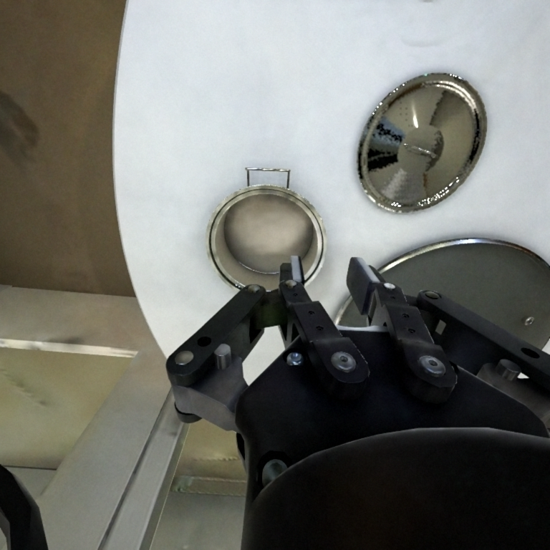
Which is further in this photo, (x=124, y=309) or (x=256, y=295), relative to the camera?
(x=124, y=309)

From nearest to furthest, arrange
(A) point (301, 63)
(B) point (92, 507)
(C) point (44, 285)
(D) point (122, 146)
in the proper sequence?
(A) point (301, 63), (D) point (122, 146), (B) point (92, 507), (C) point (44, 285)

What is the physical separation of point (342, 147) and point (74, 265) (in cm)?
128.8

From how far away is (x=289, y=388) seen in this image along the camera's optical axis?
71mm

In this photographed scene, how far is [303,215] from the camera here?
225mm

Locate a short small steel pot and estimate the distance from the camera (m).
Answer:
[277,233], 0.232 m

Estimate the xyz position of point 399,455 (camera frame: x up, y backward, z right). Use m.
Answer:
(-0.026, -0.035, 0.018)

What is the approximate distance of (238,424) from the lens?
2.56 inches

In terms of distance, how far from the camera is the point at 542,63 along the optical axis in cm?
17.1

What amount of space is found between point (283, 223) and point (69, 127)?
1.030m

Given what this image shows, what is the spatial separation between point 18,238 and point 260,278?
1.326m

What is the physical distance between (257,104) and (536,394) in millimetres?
223

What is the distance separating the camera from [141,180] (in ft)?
0.705

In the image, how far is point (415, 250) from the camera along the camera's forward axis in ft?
0.759

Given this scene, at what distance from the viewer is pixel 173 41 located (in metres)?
0.171

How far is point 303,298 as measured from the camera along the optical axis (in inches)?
4.35

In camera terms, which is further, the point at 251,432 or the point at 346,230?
the point at 346,230

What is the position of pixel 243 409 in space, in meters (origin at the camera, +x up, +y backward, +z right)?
(-0.036, -0.065, -0.009)
